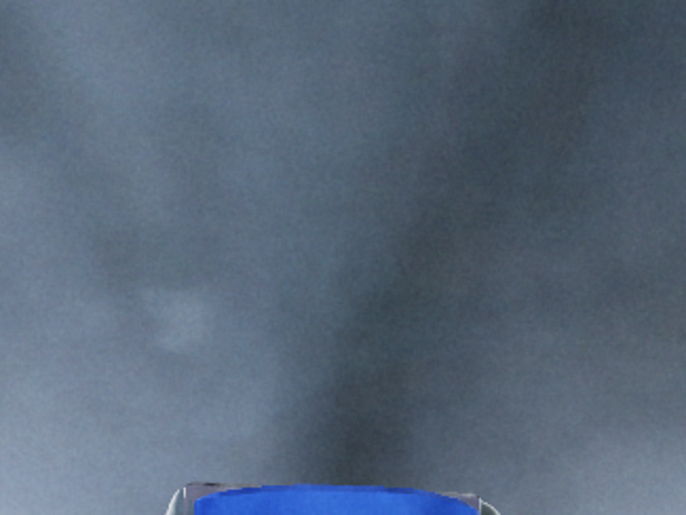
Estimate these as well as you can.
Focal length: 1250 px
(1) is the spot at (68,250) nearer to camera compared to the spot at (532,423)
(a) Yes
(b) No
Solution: a
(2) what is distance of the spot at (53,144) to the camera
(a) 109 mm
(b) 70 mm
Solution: a
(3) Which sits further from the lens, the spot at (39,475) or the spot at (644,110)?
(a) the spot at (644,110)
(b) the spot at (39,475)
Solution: b
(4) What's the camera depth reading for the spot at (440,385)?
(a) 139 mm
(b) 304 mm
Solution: a
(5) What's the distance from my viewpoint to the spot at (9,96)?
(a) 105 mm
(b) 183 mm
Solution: a
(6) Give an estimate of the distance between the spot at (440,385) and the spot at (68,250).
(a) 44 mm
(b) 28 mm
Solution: a
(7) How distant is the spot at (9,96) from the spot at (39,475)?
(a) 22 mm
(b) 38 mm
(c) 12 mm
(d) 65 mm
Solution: d
